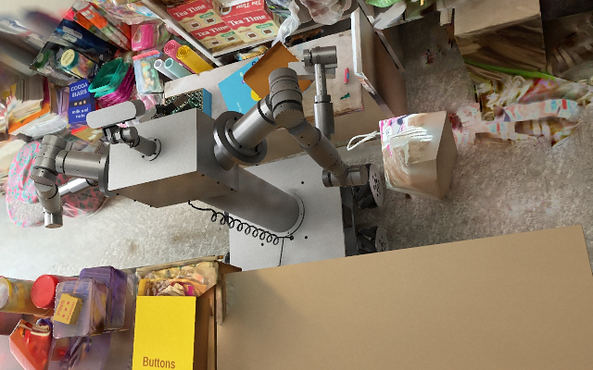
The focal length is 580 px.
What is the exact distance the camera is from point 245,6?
6.616ft

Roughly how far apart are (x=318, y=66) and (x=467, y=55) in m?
0.736

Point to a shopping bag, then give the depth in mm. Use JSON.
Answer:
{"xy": [429, 146], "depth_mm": 1950}

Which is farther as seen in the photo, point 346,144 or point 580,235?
point 346,144

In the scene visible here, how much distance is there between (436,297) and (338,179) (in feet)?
1.454

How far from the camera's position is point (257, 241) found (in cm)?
227.6

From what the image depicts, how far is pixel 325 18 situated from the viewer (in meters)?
2.002

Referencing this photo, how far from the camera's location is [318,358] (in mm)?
1515

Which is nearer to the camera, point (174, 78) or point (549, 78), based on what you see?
point (549, 78)

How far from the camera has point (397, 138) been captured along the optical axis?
2.039 meters

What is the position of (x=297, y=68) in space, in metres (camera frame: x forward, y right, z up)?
(1.858, 0.004, 0.374)

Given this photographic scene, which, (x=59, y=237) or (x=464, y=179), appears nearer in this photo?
(x=464, y=179)

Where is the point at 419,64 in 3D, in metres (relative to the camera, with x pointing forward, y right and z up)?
(2.507, 0.532, 0.524)

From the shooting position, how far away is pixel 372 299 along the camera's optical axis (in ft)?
4.904

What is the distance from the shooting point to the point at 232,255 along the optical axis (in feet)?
7.573

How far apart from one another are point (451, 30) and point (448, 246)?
1.352 metres

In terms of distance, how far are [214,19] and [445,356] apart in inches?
54.27

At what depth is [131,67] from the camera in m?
2.627

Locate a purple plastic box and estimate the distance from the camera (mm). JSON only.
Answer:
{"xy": [117, 311], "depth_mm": 1690}
